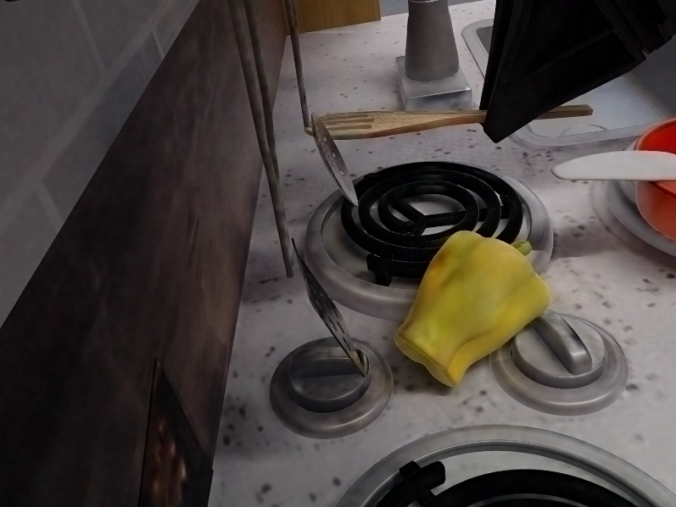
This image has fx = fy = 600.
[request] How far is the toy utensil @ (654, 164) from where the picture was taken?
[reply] Approximately 278 millimeters
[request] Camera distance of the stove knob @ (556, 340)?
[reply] Approximately 244 millimeters
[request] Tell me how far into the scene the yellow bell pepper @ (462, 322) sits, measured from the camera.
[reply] Approximately 238 millimeters
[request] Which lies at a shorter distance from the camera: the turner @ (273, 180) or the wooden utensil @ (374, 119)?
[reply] The turner
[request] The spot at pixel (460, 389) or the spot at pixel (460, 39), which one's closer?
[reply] The spot at pixel (460, 389)
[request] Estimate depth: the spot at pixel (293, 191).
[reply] Approximately 402 millimeters
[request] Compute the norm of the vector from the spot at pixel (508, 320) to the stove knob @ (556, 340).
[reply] Approximately 21 millimeters
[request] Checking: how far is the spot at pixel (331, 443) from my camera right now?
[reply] Approximately 244 millimeters
